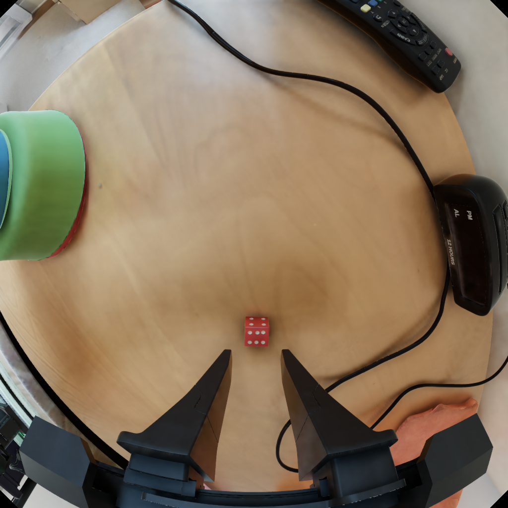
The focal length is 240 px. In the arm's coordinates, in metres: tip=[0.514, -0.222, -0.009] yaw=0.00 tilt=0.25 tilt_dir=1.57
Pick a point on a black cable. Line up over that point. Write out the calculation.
Black cable: at (356, 92)
Spot straight below the gripper: (256, 342)
Error right in the image: about 0.053 m
Error up in the image: about 0.145 m
Image right, in the arm's axes = (cos(yaw), sin(yaw)) = (cos(0.00), sin(0.00)) = (1.000, 0.000)
Image up, in the arm's axes = (-sin(yaw), cos(yaw)) = (0.000, 1.000)
Move = error right * image right + error up * image up = 0.053 * (1.000, 0.000) + 0.145 * (0.000, 1.000) = (0.053, 0.145) m
New position = tip + move = (0.514, -0.222) + (0.053, 0.145) = (0.567, -0.077) m
Distance to move = sqrt(0.053^2 + 0.145^2) = 0.154 m
Lined up to begin with (within 0.02 m)? 0.154 >= 0.02, so no
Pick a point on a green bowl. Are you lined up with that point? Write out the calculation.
Green bowl: at (40, 185)
Spot straight below the gripper: (256, 342)
Error right in the image: about -0.122 m
Error up in the image: about 0.101 m
Image right, in the arm's axes = (cos(yaw), sin(yaw)) = (cos(0.00), sin(0.00)) = (1.000, 0.000)
Image up, in the arm's axes = (-sin(yaw), cos(yaw)) = (0.000, 1.000)
Move = error right * image right + error up * image up = -0.122 * (1.000, 0.000) + 0.101 * (0.000, 1.000) = (-0.122, 0.101) m
New position = tip + move = (0.514, -0.222) + (-0.122, 0.101) = (0.392, -0.121) m
Distance to move = sqrt((-0.122)^2 + 0.101^2) = 0.158 m
Lined up (within 0.02 m)? 0.158 >= 0.02, so no
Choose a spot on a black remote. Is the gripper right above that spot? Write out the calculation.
Black remote: at (382, 25)
Spot straight below the gripper: (256, 342)
Error right in the image: about 0.080 m
Error up in the image: about 0.204 m
Image right, in the arm's axes = (cos(yaw), sin(yaw)) = (cos(0.00), sin(0.00)) = (1.000, 0.000)
Image up, in the arm's axes = (-sin(yaw), cos(yaw)) = (0.000, 1.000)
Move = error right * image right + error up * image up = 0.080 * (1.000, 0.000) + 0.204 * (0.000, 1.000) = (0.080, 0.204) m
New position = tip + move = (0.514, -0.222) + (0.080, 0.204) = (0.594, -0.018) m
Distance to move = sqrt(0.080^2 + 0.204^2) = 0.219 m
Lined up (within 0.02 m)? 0.219 >= 0.02, so no
